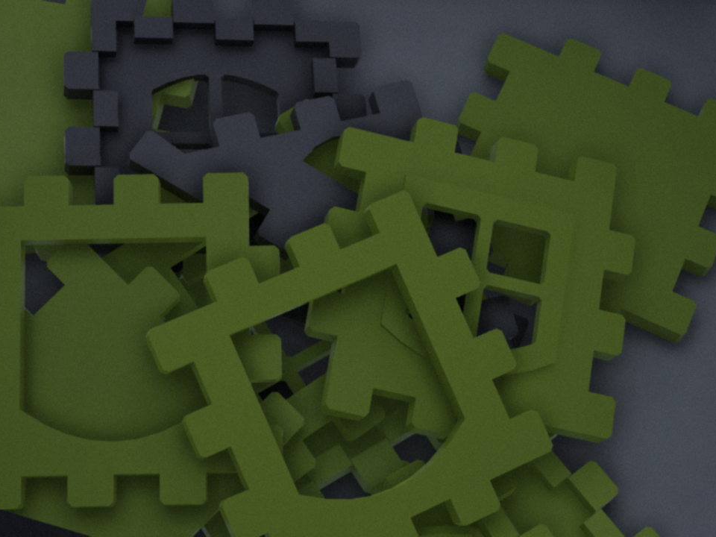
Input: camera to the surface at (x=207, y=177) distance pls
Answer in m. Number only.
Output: 0.277
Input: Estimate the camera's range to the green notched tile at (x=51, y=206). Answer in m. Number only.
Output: 0.275
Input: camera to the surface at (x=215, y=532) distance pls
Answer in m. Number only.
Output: 0.277
